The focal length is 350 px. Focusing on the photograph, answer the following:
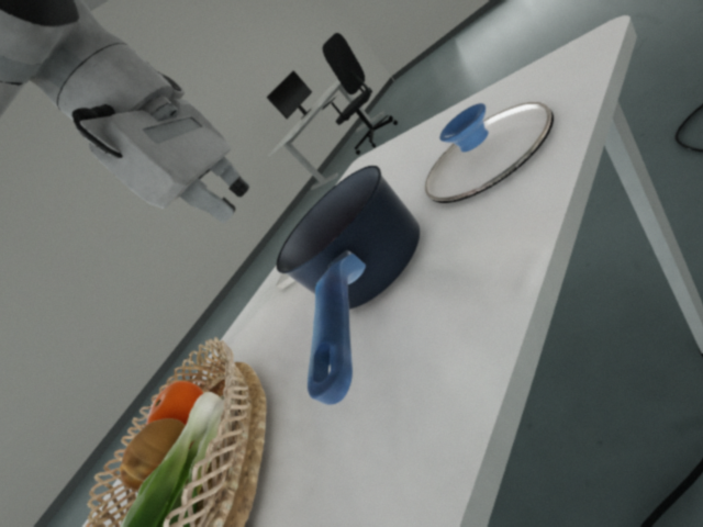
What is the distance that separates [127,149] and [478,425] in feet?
1.06

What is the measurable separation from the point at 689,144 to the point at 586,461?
3.558 feet

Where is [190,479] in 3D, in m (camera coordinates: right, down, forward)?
(-0.159, 0.213, 0.347)

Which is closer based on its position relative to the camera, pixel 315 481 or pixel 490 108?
pixel 315 481

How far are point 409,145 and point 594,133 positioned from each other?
0.38 meters

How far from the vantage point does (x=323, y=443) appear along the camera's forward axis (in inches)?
11.74

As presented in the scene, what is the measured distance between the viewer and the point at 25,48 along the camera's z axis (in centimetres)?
24.2

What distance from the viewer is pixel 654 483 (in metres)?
0.67

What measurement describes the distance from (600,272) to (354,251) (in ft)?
3.37

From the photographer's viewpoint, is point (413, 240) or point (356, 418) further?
point (413, 240)

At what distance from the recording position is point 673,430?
699 millimetres

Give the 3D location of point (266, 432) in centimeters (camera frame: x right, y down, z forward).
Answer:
(-9.0, 17.9, 37.0)

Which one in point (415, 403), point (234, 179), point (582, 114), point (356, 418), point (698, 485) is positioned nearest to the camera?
point (415, 403)

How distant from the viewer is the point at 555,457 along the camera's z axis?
0.82 metres

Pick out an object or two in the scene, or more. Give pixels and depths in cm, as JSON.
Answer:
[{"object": "glass lid", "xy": [493, 152], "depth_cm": 37.7}, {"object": "dark blue saucepan", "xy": [386, 234], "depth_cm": 36.5}, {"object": "basket", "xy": [235, 474], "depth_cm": 32.6}]

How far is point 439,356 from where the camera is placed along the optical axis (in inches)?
10.59

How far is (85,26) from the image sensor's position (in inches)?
11.76

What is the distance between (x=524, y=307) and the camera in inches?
9.55
